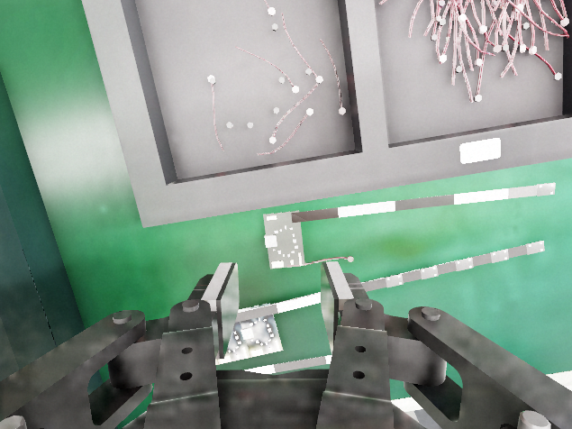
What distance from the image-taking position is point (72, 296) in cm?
23.6

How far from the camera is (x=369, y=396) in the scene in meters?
0.07

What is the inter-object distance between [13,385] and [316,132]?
0.17 meters

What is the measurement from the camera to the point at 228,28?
19.2 cm

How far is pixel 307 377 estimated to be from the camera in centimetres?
8.4

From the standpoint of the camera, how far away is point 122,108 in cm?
18.1

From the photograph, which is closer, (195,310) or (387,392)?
(387,392)

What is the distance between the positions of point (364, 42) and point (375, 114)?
0.110 ft

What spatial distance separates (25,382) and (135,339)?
27 mm

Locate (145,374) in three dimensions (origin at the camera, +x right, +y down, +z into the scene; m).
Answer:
(-0.041, 0.046, 0.106)

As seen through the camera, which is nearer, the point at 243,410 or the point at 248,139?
the point at 243,410

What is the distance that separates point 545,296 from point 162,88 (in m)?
0.27

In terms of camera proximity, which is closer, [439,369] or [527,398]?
[527,398]

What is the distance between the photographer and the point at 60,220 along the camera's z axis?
226 millimetres

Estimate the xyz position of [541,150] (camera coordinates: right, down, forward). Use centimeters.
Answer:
(13.1, -3.2, 18.6)

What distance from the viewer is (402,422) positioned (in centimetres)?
7.0

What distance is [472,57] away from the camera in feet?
0.64
